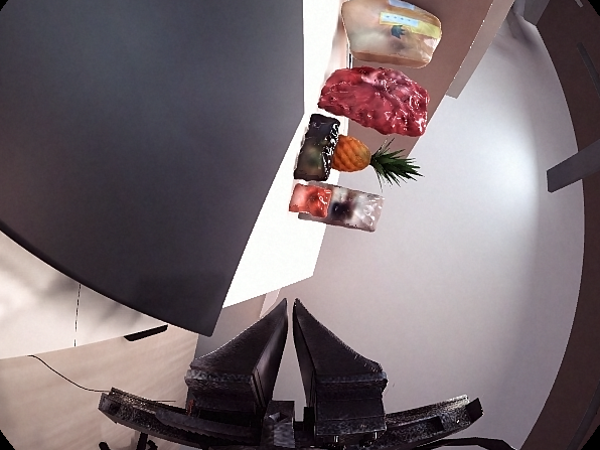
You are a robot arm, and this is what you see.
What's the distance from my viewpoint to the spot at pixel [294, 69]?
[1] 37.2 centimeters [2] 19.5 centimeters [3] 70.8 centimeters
2
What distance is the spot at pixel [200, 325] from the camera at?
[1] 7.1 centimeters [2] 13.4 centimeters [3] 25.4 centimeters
2
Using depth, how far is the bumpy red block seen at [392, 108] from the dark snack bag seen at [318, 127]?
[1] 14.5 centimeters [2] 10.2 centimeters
1
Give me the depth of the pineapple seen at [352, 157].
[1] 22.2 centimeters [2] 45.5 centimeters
2
